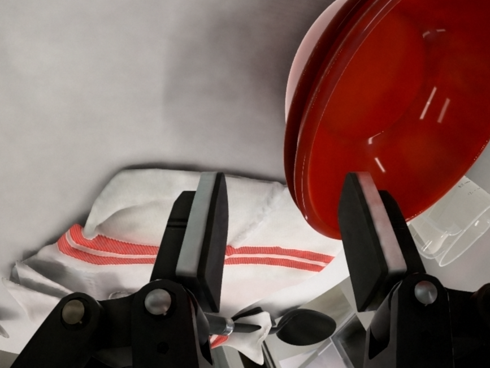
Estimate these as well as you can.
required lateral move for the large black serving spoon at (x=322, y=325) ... right
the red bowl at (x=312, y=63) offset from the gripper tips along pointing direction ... 1.0 in
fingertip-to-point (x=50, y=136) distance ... 5.0 in
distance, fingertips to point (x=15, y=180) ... 6.3 in
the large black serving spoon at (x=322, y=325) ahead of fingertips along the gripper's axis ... 3.3 in
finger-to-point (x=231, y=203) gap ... 4.1 in
